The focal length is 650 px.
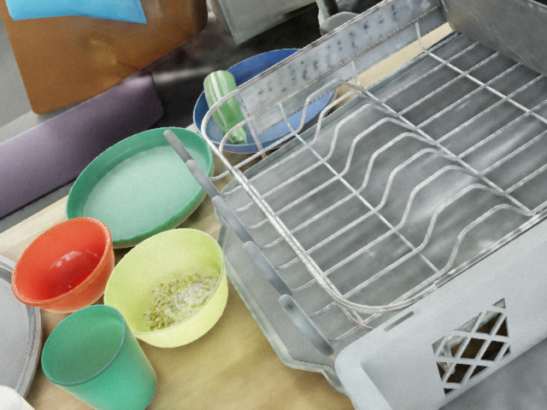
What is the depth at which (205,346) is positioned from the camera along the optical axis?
1.955 ft

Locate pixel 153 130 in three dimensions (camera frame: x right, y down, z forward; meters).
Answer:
(-0.151, -0.094, 0.821)

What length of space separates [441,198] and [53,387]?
0.402m

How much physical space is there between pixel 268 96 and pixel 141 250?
0.665 ft

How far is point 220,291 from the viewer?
1.927 feet

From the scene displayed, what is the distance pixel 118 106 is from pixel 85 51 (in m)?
0.230

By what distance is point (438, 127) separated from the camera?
647mm

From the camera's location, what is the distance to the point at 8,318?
0.698 m

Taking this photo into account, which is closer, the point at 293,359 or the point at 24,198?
the point at 293,359

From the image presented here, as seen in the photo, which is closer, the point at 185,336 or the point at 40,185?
the point at 185,336

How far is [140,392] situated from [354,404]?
0.211m

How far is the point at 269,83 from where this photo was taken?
0.665 m

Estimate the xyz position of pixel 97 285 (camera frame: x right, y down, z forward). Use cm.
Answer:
(-17.3, 8.0, 64.2)

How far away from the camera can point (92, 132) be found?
7.664 feet

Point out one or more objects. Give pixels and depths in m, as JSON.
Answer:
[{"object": "green cup", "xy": [80, 366], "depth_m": 0.573}, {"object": "yellow-green bowl", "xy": [137, 272], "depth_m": 0.648}, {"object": "grey dish rack", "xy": [365, 48], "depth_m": 0.696}, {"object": "red-orange bowl", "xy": [80, 277], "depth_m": 0.706}, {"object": "grains", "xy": [157, 328], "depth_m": 0.622}]

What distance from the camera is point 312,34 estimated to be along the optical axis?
2355 millimetres

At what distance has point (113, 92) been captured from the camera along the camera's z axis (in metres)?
2.488

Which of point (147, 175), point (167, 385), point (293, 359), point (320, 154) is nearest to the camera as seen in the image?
point (293, 359)
